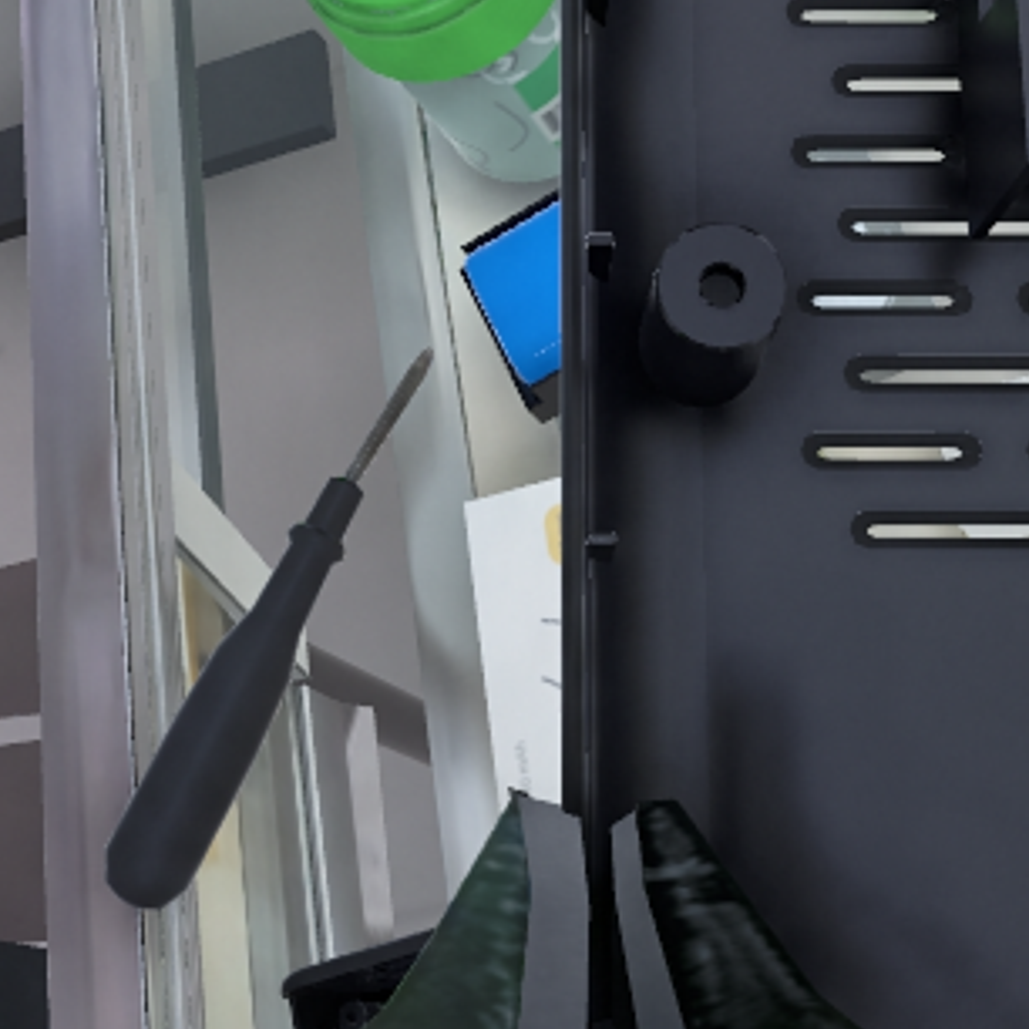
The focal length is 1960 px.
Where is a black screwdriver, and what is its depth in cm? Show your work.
Position in the image: (203, 761)
Endpoints: (127, 904), (411, 363)
Size in the image = √((411 - 127)² + (904 - 363)²) = 611 px
True size ≈ 13.3 cm
Depth = focal length · true size / size in the image = 1960 · 13.3 / 611 = 42.7 cm
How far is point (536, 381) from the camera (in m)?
0.433
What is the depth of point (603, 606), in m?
0.141
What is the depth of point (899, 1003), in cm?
13.8
